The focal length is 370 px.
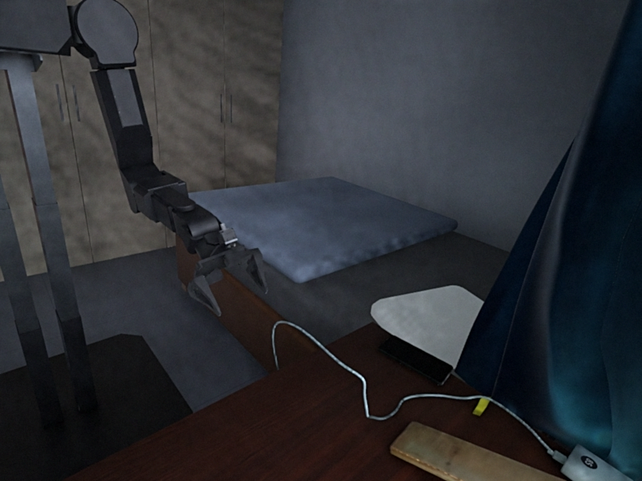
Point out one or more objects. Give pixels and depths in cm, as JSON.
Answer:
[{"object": "white charging cable", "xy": [557, 455], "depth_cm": 62.2}]

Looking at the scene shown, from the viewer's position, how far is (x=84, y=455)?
1056 millimetres

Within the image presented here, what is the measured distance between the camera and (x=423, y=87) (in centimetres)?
218.8

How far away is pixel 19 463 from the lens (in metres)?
1.018

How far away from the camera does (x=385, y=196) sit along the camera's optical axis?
96.08 inches

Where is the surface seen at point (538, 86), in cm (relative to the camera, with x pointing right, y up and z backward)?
(102.9, 72.9, -174.9)

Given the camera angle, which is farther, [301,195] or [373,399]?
[301,195]

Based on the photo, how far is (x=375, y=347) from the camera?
0.859 metres

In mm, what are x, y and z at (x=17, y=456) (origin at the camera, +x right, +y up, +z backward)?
(-851, -605, -1034)

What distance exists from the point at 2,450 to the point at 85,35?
113.6cm

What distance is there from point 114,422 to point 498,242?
1932mm

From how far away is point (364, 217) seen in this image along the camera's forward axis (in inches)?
78.95

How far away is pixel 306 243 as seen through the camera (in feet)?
5.281

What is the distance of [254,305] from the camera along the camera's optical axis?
5.369 feet

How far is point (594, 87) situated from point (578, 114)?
0.388 ft

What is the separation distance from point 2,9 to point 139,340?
3.924ft

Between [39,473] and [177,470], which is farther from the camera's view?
[39,473]

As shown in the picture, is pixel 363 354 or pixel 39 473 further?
pixel 39 473
